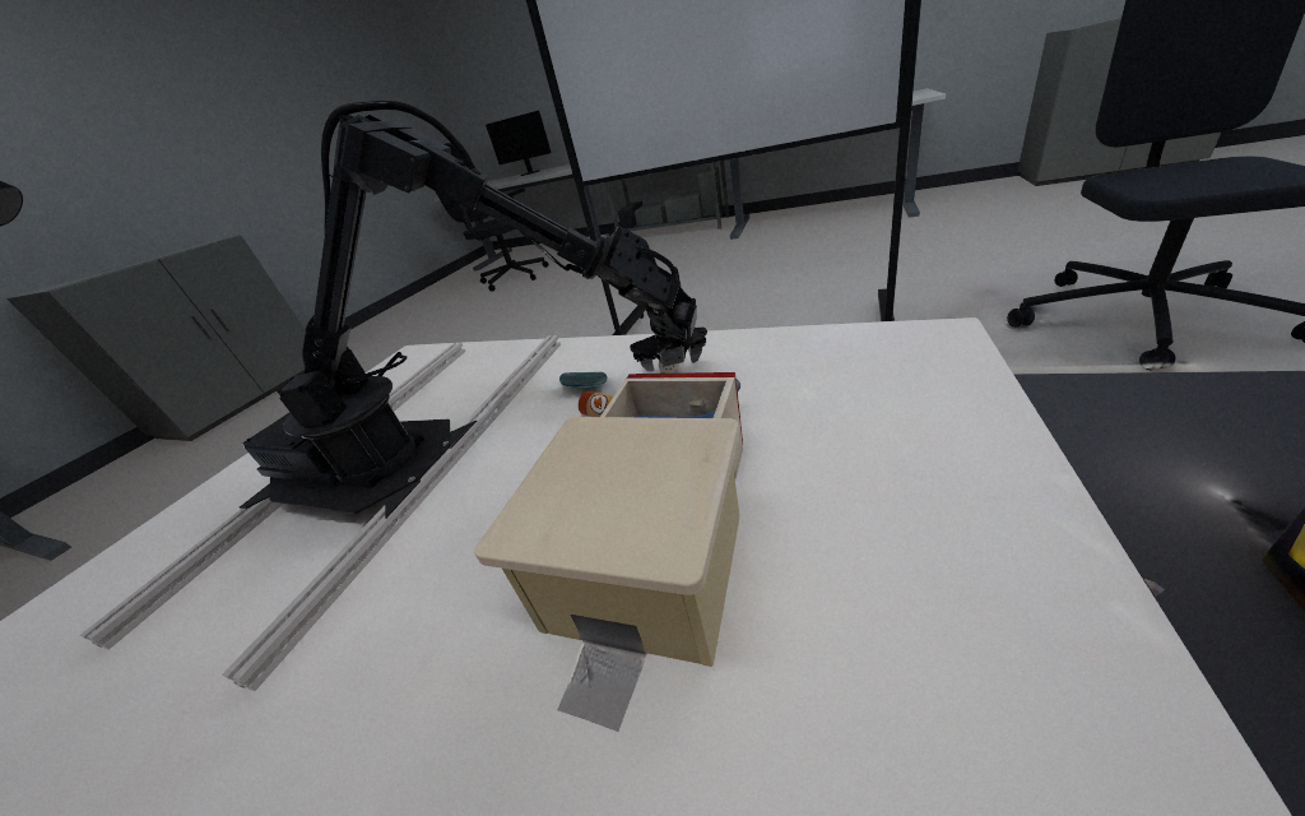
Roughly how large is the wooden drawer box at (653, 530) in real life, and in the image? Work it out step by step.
Real size ≈ 17.4 cm
Opposite edges: (506, 504), (735, 545)
Apparent size = √((735 − 506)² + (545 − 504)²) = 233 px
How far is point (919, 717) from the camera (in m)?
0.259
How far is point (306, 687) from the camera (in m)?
0.353
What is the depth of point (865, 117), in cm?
158.4
